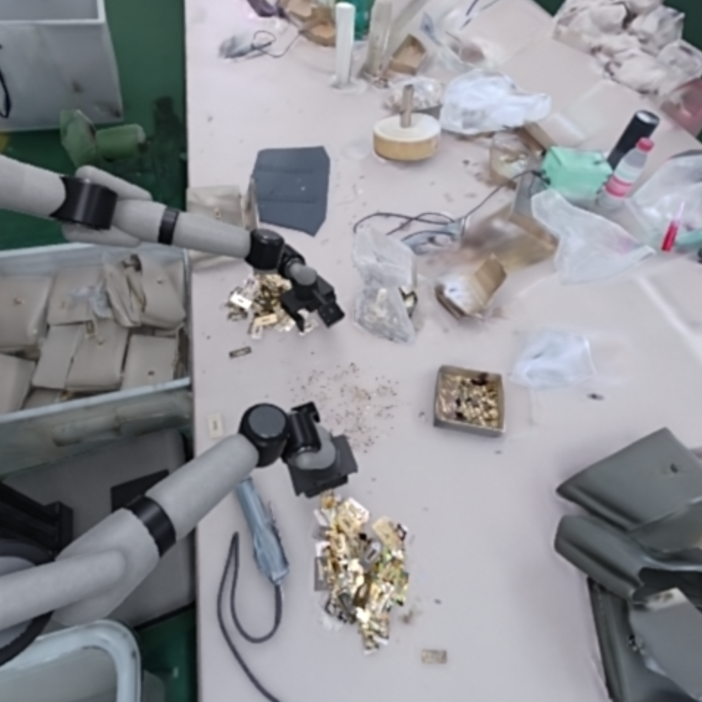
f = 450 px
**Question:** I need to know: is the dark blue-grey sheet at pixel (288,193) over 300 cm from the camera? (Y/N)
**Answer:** N.

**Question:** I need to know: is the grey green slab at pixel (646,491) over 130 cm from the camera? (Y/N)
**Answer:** N.

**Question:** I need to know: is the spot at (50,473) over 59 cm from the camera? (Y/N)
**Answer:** Y.

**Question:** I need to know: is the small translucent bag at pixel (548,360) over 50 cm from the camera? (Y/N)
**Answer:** Y.

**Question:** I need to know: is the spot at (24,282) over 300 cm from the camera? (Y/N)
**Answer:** N.

